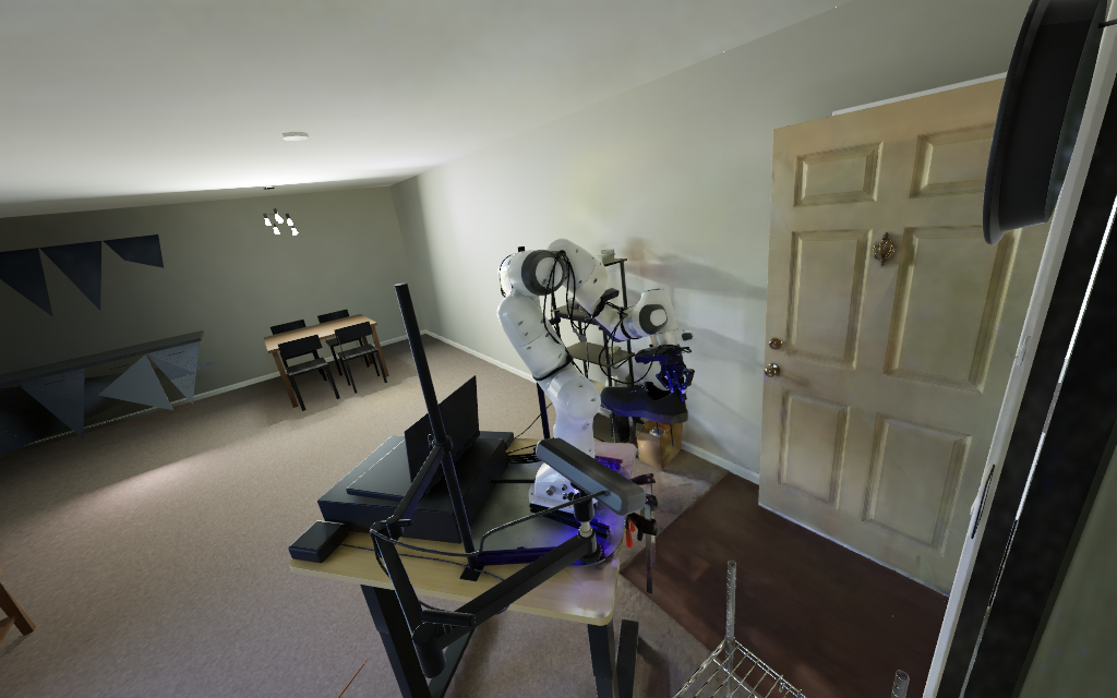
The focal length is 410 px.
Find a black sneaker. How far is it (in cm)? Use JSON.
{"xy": [611, 397], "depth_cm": 139.6}
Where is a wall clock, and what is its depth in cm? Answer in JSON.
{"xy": [1057, 99], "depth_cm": 35.3}
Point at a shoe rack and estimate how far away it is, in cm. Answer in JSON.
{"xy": [728, 639], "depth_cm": 121.9}
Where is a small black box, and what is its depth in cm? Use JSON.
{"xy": [324, 539], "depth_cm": 114.4}
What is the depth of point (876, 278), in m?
1.639
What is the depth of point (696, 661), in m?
1.713
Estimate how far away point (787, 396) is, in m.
2.096
